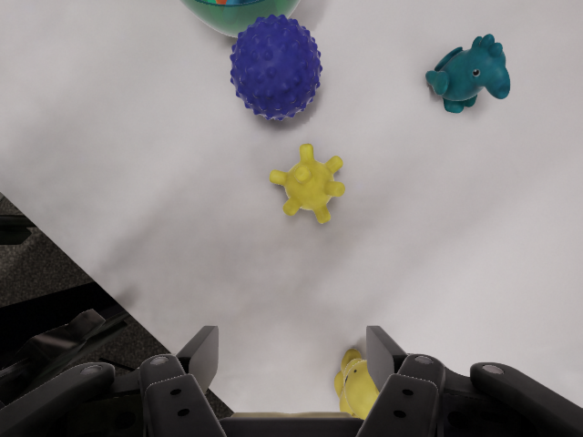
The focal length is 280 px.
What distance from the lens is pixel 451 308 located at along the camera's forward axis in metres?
0.295

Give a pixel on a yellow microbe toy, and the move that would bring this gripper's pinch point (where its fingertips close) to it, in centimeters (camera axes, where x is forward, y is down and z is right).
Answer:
(301, 179), offset (9.2, -9.4, 0.9)

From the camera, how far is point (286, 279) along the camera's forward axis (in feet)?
0.981

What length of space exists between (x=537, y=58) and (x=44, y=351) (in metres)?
0.551

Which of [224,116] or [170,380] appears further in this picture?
[224,116]

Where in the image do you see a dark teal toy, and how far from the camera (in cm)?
(485, 60), 23.9 cm

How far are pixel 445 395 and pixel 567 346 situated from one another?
32.9 cm

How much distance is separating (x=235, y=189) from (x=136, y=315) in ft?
0.566

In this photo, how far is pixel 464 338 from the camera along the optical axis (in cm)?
29.4

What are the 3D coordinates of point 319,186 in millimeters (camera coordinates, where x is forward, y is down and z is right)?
(249, -29, 25)

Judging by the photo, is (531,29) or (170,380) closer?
(170,380)

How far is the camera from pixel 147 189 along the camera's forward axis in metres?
0.305

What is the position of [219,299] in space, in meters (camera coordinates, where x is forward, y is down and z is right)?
(0.300, 0.086, -0.078)

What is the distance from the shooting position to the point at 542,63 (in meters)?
0.300

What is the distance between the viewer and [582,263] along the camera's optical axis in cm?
29.3

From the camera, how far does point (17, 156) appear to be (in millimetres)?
309

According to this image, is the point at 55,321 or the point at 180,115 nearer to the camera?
the point at 180,115

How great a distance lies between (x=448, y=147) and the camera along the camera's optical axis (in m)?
0.299

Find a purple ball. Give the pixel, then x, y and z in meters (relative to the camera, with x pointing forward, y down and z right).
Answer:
[267, 76], at (0.227, -0.116, -0.020)

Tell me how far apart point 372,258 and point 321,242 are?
0.057 meters
